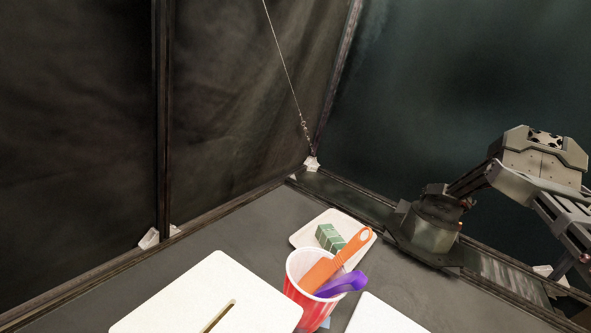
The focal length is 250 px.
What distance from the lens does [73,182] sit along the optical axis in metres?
0.335

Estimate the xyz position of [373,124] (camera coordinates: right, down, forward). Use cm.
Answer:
(25.2, -13.7, 81.0)

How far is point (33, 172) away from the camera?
29.5 cm

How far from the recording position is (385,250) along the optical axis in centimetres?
63.3

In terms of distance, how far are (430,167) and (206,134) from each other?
2.250 ft

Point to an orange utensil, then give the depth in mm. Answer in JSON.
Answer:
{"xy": [322, 275], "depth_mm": 399}

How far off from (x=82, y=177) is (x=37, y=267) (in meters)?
0.136

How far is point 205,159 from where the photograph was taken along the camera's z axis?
52.3cm

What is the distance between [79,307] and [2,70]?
31.5cm

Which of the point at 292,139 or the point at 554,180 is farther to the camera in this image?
the point at 292,139

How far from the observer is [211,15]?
0.403m

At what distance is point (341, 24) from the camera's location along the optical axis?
778 millimetres

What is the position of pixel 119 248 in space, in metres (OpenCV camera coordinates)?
(-0.309, 0.145, 0.443)

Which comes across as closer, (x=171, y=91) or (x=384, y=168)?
(x=171, y=91)

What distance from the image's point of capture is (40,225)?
32.2cm

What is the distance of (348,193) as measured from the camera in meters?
0.862

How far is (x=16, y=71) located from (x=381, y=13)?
786 mm

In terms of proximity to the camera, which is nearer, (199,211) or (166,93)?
(166,93)
